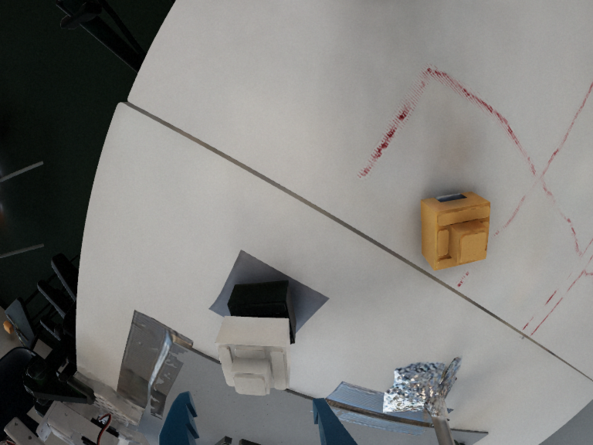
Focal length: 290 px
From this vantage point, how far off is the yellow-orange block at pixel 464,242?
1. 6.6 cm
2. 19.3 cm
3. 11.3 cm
3
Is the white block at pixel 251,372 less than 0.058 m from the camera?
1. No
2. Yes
1
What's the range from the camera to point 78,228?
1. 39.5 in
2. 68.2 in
1
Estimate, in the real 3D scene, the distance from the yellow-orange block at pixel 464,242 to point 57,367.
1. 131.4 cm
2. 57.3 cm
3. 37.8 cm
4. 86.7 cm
3
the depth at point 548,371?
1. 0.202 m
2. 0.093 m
1
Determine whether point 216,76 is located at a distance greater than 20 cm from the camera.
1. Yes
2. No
2
